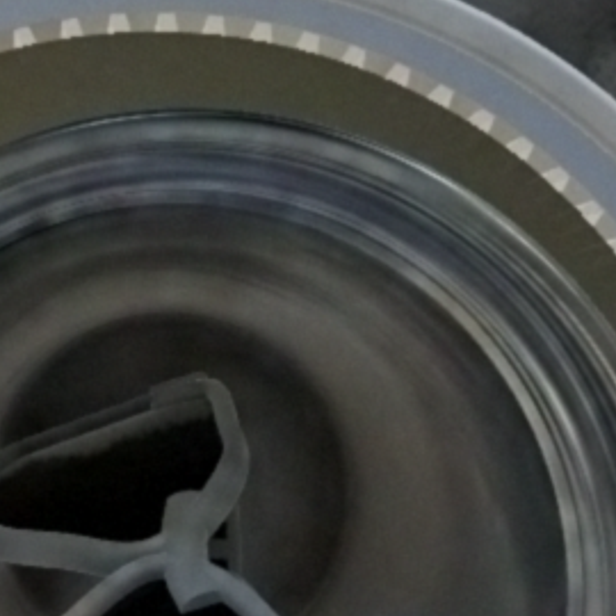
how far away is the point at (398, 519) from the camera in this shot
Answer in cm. 22.5 cm.
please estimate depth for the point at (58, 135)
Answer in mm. 131 mm.
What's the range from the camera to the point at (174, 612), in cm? 17.7 cm.
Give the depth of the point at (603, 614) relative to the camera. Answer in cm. 15.0 cm.
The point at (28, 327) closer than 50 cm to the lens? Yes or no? Yes.
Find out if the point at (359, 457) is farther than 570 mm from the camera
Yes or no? No.
